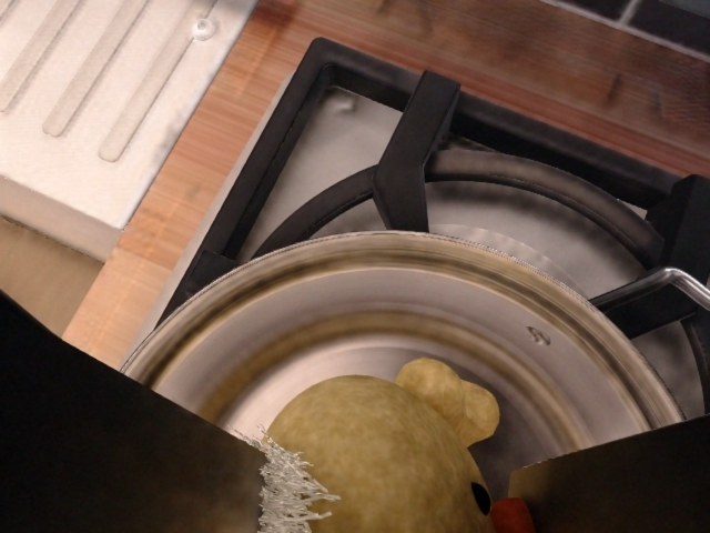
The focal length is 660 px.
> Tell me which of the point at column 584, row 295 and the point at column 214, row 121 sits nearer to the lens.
point at column 584, row 295
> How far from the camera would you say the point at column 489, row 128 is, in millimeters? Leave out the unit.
161
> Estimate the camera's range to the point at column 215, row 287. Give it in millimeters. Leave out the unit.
107
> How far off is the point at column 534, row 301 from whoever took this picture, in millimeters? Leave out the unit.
110
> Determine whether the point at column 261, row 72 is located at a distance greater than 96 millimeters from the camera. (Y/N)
Y.
